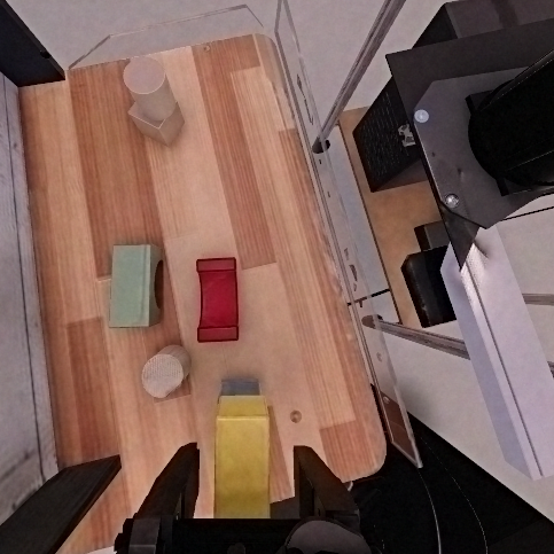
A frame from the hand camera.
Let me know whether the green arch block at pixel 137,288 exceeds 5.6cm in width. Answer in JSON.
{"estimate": false}

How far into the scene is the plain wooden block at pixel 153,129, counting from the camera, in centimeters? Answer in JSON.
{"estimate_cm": 21.5}

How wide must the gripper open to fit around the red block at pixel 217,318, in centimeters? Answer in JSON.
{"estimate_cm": 3.0}

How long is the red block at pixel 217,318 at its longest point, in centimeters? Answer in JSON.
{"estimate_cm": 5.9}

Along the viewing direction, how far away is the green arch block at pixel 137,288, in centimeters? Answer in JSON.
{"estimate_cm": 19.0}

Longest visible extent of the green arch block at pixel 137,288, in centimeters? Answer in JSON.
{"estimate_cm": 5.9}

